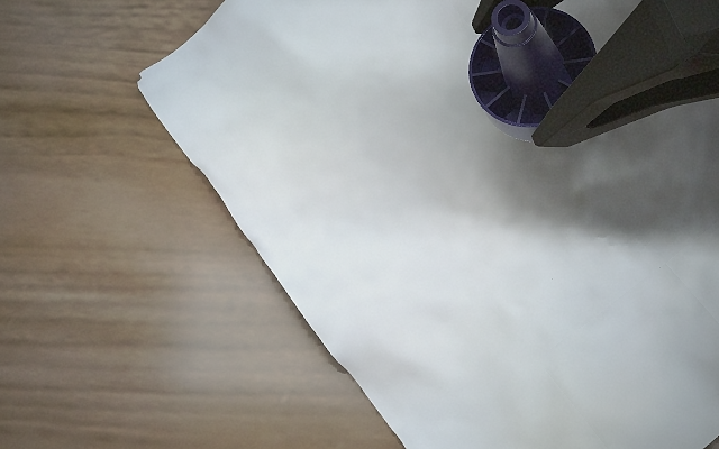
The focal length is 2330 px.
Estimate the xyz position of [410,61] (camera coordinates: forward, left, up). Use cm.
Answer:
(71.3, -1.6, 5.0)

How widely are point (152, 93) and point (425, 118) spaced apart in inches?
3.44

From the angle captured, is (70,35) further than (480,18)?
Yes

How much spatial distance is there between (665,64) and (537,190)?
0.128 metres

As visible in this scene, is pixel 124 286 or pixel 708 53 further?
pixel 124 286

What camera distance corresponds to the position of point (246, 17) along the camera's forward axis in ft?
2.369

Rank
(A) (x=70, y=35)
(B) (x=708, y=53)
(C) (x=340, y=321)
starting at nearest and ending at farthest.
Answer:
(B) (x=708, y=53), (C) (x=340, y=321), (A) (x=70, y=35)

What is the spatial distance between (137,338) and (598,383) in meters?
0.142

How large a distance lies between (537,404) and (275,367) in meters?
0.081

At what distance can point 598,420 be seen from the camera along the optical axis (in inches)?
26.62

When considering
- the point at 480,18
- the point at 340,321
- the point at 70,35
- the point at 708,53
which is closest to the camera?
the point at 708,53

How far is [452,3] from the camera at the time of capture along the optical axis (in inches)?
28.40

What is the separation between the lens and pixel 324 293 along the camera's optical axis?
699mm

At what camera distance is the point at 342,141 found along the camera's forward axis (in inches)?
27.99

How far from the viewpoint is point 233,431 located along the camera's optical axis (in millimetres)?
702

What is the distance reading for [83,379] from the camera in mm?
714

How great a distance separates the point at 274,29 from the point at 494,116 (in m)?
0.104

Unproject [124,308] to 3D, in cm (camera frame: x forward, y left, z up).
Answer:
(71.7, 7.2, -2.6)

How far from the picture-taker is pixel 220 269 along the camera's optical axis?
71.5 centimetres

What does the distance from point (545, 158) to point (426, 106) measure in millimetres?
40

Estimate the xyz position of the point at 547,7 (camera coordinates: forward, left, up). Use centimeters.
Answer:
(65.0, -5.2, 6.1)

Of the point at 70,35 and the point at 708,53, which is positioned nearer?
the point at 708,53

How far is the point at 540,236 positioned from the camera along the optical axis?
696 mm
